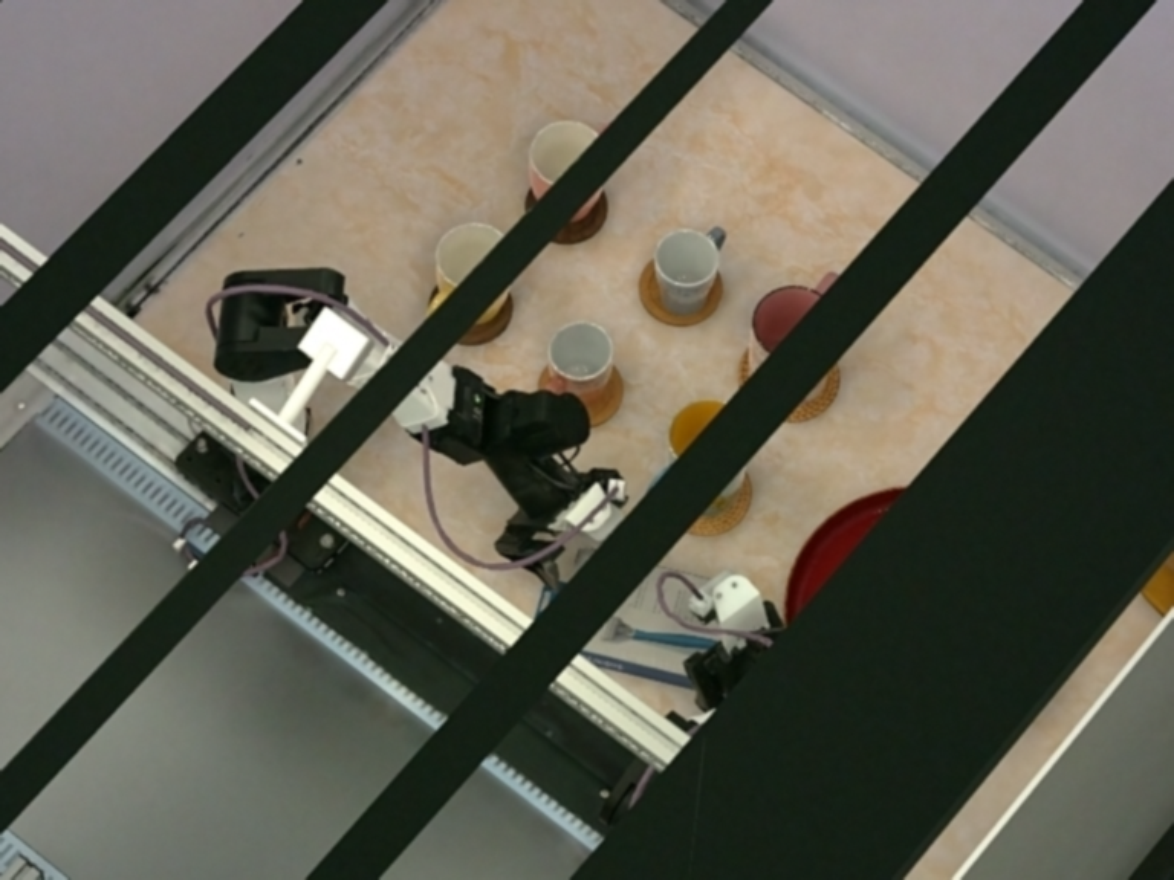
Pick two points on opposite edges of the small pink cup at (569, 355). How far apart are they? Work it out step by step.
Actual span ≈ 7.0 cm
Edges: (548, 346), (609, 374)
Apparent span = √((609 − 548)² + (374 − 346)²) = 67 px
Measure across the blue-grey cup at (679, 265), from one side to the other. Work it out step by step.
Actual span ≈ 7.0 cm
Edges: (654, 259), (715, 275)
Apparent span = √((715 − 654)² + (275 − 259)²) = 63 px
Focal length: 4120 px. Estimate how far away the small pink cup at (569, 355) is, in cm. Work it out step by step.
Depth = focal length × actual span / apparent span = 4120 × 7.0 / 67 = 430.4 cm
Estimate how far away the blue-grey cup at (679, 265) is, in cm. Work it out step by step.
Depth = focal length × actual span / apparent span = 4120 × 7.0 / 63 = 457.8 cm
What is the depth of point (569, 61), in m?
4.594
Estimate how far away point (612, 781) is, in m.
4.214
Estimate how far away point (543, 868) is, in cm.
417.2
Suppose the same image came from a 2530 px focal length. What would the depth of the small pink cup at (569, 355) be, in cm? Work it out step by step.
Depth = focal length × actual span / apparent span = 2530 × 7.0 / 67 = 264.3 cm
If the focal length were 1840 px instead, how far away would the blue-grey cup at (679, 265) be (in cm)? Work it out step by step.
Depth = focal length × actual span / apparent span = 1840 × 7.0 / 63 = 204.4 cm
